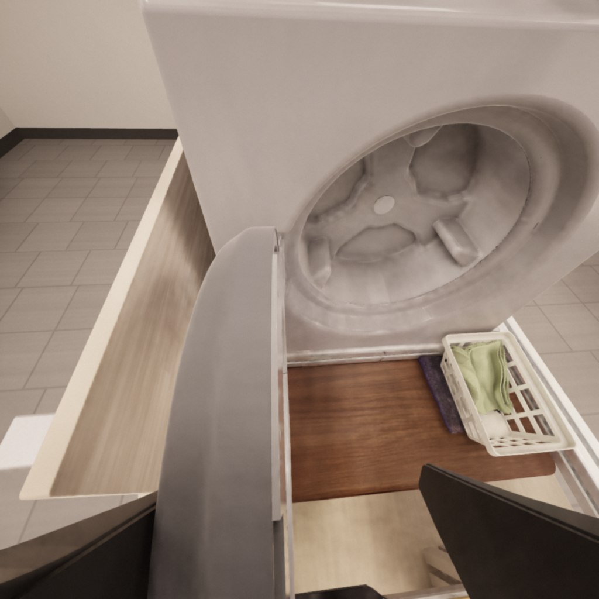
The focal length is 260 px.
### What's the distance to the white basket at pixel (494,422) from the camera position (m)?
Roughly 0.352 m

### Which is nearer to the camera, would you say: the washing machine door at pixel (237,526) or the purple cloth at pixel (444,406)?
The washing machine door

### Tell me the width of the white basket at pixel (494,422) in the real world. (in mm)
Roughly 110 mm

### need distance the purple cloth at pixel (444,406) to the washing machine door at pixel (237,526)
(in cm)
Roughly 40.0 cm

